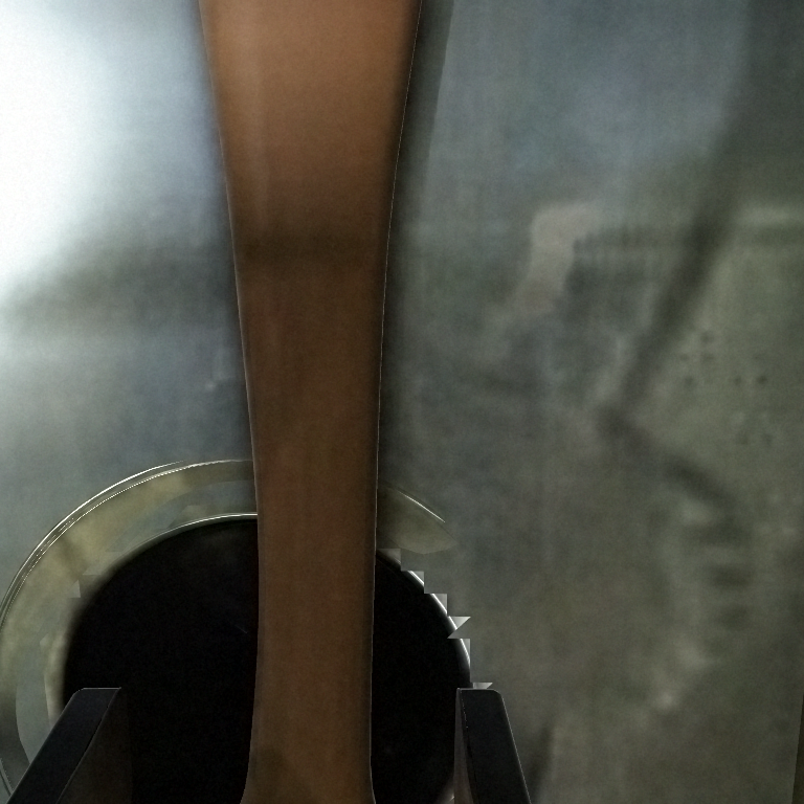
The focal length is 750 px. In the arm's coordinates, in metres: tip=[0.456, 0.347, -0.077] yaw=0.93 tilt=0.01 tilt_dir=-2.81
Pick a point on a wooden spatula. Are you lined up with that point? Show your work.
Wooden spatula: pixel (283, 64)
Going straight down, the gripper lands at: (305, 656)
Gap right in the image ≈ -0.001 m
Gap up in the image ≈ 0.105 m
Image right, in the arm's axes = (cos(yaw), sin(yaw)) = (cos(0.93), sin(0.93)) = (0.598, 0.802)
Image up, in the arm's axes = (-sin(yaw), cos(yaw)) = (-0.802, 0.598)
Move = gap right × image right + gap up × image up = -0.001 × (0.598, 0.802) + 0.105 × (-0.802, 0.598) = (-0.085, 0.062) m
Goal = tip + move = (0.456, 0.347) + (-0.085, 0.062) = (0.371, 0.409) m
Distance to move = √((-0.085)² + 0.062²) = 0.105 m
Lined up (within 0.02 m)? 0.105 ≥ 0.02, so no
